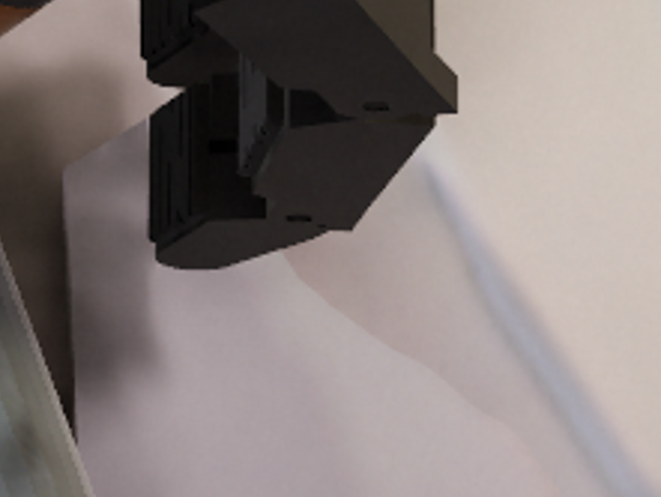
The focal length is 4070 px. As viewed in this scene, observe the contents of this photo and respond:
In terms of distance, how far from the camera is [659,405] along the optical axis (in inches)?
24.52

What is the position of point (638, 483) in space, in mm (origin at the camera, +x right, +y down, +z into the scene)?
(47, 35, 619)

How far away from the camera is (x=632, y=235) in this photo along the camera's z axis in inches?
24.99

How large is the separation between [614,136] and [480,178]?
2.2 centimetres

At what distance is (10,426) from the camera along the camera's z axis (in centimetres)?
58.8

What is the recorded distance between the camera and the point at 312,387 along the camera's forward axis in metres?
0.636

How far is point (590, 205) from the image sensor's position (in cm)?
63.8

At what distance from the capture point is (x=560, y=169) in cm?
64.1

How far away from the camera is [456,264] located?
63.9cm

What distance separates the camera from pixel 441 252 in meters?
0.640

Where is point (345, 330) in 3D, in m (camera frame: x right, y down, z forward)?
(0.002, 0.013, 0.639)

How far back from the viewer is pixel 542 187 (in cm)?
64.0

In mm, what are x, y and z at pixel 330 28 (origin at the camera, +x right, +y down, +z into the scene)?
(0, -28, 516)

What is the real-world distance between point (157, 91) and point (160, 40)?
0.045 meters
